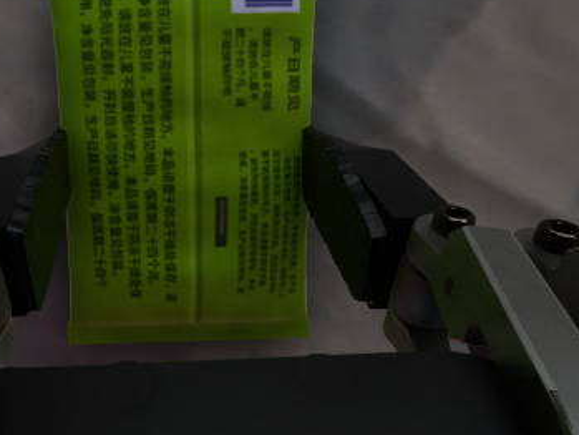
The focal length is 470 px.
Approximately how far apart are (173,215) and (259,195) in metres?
0.022

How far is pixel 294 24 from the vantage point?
11.4cm

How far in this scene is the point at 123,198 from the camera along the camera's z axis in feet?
0.360

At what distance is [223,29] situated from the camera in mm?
108

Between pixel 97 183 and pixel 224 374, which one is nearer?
pixel 224 374

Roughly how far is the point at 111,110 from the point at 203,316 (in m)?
0.060

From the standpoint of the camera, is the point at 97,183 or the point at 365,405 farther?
the point at 97,183

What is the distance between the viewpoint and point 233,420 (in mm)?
45

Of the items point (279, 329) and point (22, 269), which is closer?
point (22, 269)

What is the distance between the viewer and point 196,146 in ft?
0.367

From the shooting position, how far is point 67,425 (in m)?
0.041

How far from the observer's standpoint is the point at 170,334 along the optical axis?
0.433 ft

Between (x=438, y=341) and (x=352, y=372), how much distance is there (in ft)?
0.119

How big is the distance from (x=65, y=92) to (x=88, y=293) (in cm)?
5.2

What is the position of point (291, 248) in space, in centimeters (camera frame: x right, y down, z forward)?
(-0.1, 0.8, 12.7)

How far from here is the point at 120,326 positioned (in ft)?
0.414

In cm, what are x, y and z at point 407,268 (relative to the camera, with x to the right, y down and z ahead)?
(1.7, 0.8, 8.3)
